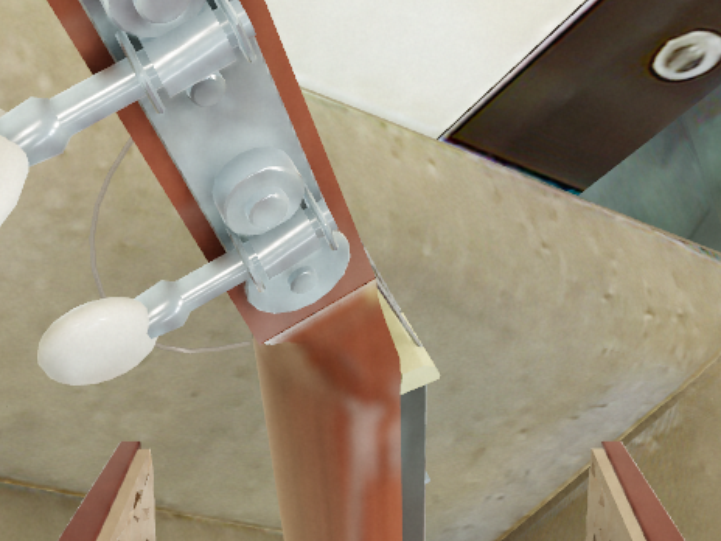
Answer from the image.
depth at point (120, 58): 11 cm
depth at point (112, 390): 88 cm
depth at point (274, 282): 15 cm
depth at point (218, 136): 12 cm
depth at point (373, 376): 20 cm
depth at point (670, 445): 102 cm
